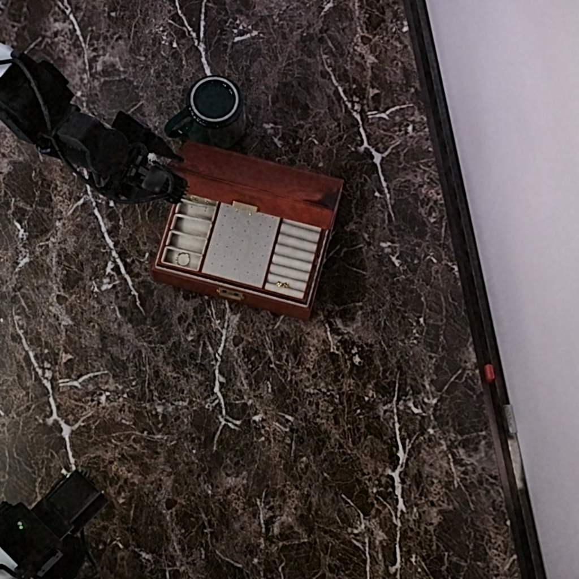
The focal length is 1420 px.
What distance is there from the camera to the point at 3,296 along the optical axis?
6.667 feet

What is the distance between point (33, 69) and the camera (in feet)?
5.510

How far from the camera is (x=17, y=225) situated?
2061 millimetres

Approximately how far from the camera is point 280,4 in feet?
7.119

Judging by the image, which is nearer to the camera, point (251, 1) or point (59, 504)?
point (59, 504)

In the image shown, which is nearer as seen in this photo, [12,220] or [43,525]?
[43,525]

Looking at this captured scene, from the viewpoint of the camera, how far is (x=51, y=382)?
2001 millimetres

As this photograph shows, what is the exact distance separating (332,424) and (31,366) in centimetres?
43.2

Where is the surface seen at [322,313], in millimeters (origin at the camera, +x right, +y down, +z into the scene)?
(48, 35, 2043)

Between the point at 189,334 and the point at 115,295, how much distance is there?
12.2cm

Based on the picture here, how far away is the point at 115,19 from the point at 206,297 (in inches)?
18.08

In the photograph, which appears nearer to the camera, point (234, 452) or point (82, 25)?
point (234, 452)

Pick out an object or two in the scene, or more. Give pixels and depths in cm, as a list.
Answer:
- brown jewelry box (277, 183): 190.9 cm
- dark green mug (213, 120): 202.2 cm

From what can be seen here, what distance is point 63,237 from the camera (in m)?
2.058

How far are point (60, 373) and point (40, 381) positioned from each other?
0.095ft

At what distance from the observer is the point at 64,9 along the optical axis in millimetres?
2155

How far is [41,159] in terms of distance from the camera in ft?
6.855

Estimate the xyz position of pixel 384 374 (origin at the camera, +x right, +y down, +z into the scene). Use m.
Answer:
(0.135, 0.121, 2.022)
